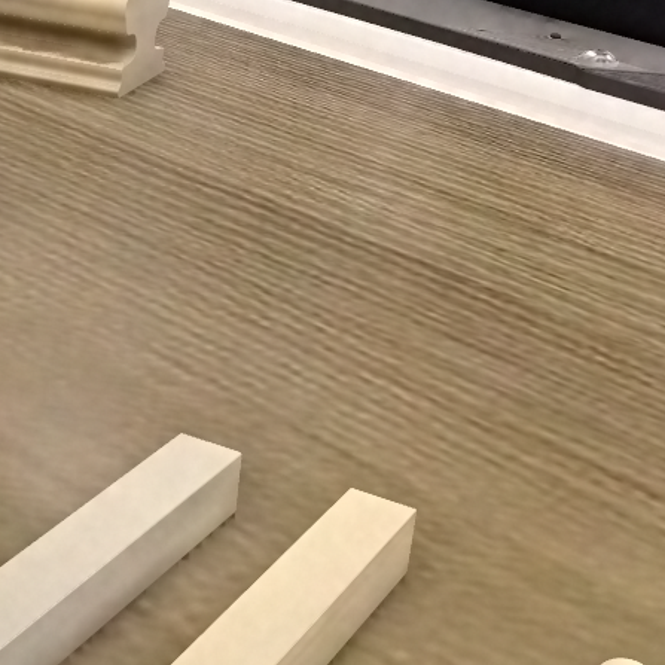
- Give the depth of the light wooden block near (42, 37) relative to the camera. [centimeters]
- around 42.5 centimeters
- Next, the distance between the light wooden block near (42, 37) and pixel (499, 420). [centimeters]
- around 20.6 centimeters
- How far from pixel (438, 310) is pixel (133, 256) (centimeters)?
- around 5.9 centimeters
- pixel (211, 490) further from lens than pixel (438, 310)
Answer yes or no.
- no
